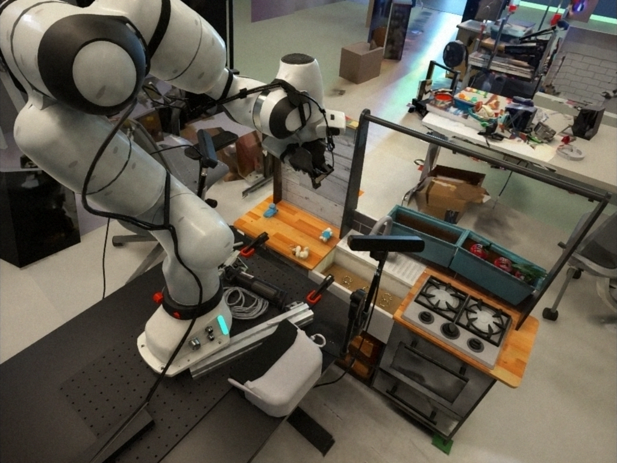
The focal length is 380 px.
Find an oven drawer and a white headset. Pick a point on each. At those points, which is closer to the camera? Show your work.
Oven drawer: pixel (408, 403), depth: about 149.2 cm
White headset: pixel (297, 359), depth: about 86.8 cm
Compare the depths: 86.8 < 149.2
Answer: white headset
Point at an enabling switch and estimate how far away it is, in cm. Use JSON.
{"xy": [270, 293], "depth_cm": 103.4}
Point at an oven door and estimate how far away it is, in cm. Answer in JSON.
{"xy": [428, 377], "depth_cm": 132.7}
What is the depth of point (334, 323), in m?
1.044
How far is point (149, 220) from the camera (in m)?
0.684
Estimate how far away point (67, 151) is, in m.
0.473
